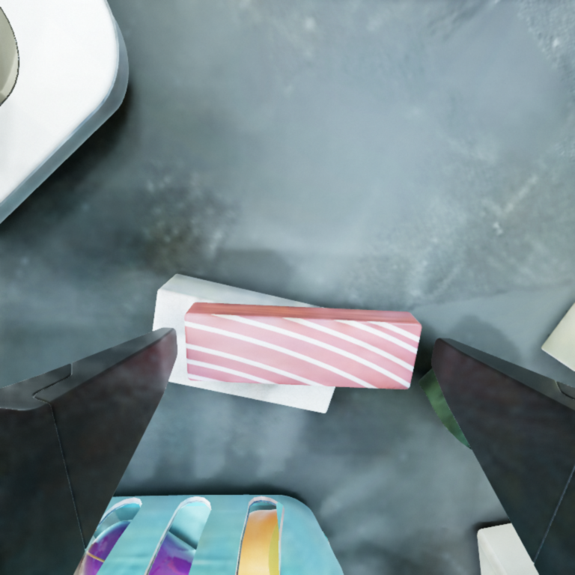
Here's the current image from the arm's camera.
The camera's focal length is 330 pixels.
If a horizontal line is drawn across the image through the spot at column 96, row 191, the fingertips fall below it.
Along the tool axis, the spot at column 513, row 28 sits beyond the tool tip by 2.9cm.
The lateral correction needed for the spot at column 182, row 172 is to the left.
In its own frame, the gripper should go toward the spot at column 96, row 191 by 7.7cm left and 5.0cm up.
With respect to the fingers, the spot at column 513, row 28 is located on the right.
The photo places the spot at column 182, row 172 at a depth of 11.8cm.
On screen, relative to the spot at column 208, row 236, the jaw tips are lower.
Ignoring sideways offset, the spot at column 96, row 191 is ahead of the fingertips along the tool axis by 2.8cm.
